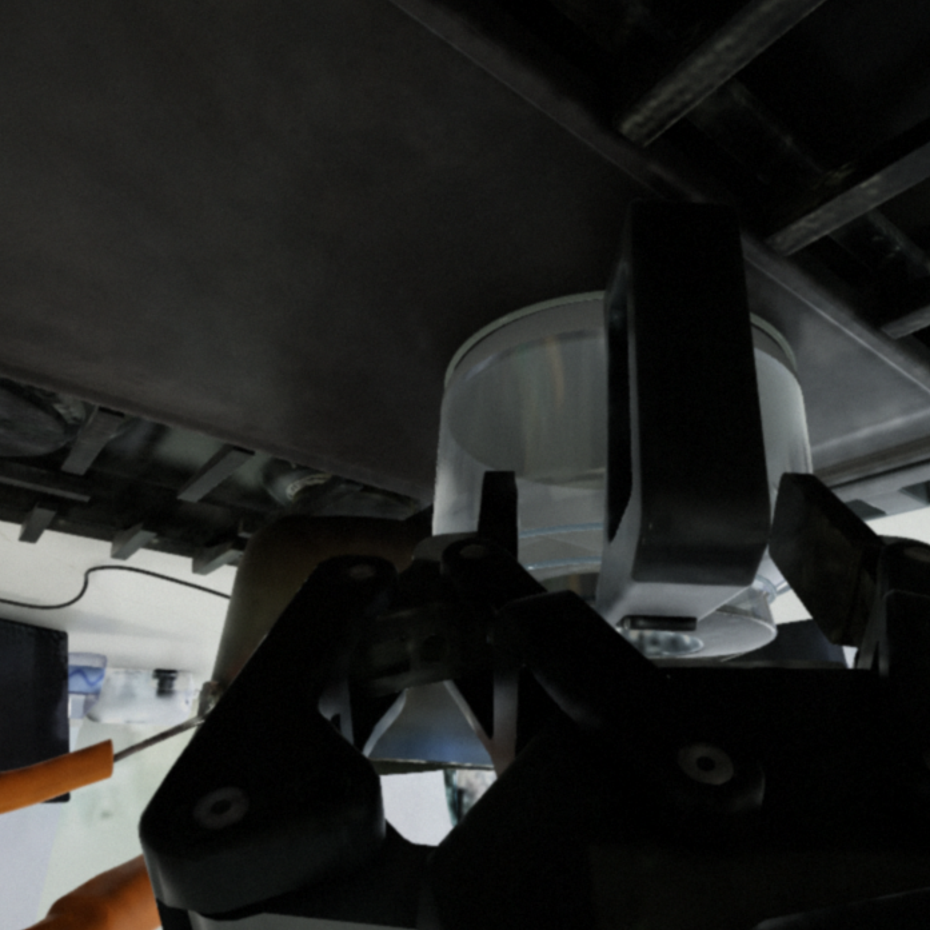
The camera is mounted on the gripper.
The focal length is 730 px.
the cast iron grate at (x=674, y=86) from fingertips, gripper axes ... right 0.3 centimetres, then up 8.9 centimetres, then forward 1.5 centimetres
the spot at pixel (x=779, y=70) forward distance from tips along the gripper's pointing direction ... 7.4 centimetres
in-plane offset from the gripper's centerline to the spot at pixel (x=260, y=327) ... left 11.4 centimetres, then up 2.3 centimetres
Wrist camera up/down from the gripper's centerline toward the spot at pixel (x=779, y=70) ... up
